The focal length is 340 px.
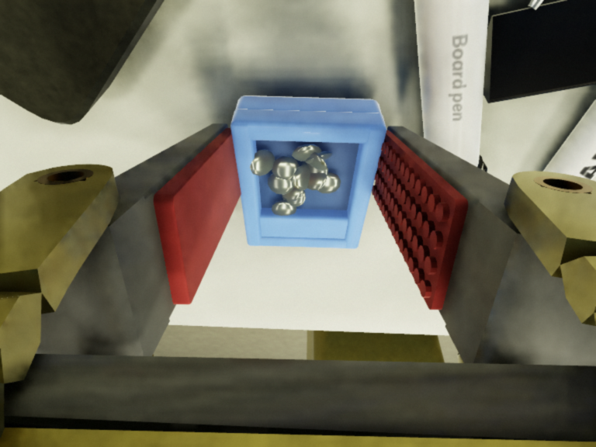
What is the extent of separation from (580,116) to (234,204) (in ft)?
0.38

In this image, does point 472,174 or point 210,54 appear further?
point 210,54

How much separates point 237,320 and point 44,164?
143 millimetres

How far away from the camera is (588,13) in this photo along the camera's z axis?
0.267ft

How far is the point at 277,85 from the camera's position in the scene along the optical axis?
0.10 meters

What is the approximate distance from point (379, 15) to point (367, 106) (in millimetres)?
23

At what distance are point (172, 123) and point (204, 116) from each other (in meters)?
0.01

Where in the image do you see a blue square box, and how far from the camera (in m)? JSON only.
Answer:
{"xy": [315, 200], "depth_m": 0.111}

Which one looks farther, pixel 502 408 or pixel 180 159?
pixel 180 159

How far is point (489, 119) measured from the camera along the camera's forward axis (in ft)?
0.37

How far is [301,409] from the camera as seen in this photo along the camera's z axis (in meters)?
0.02

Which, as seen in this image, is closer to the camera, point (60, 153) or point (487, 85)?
point (487, 85)

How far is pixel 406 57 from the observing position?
9.8cm

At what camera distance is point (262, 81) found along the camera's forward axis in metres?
0.10

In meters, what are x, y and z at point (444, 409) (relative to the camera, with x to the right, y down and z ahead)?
(0.009, 0.011, 0.021)

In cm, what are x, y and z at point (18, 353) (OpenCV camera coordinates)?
(-1.7, 0.8, 2.0)

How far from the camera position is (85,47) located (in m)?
0.08

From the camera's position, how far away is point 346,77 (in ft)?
0.34
